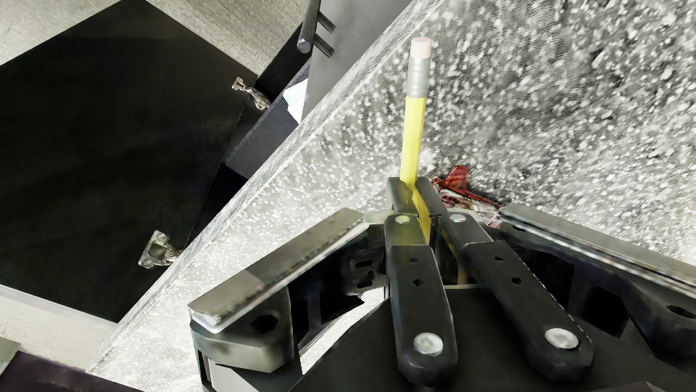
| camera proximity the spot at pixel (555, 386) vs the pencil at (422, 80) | spot at pixel (555, 386) |
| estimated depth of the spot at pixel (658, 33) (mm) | 193 |
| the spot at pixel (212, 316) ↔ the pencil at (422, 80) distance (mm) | 101 |
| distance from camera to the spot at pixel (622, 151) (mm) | 235 |
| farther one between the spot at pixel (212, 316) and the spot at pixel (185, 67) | spot at pixel (185, 67) |
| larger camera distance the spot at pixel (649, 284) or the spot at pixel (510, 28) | spot at pixel (510, 28) |
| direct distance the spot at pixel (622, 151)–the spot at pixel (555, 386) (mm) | 215 |
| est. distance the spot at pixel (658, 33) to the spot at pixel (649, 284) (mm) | 160 |
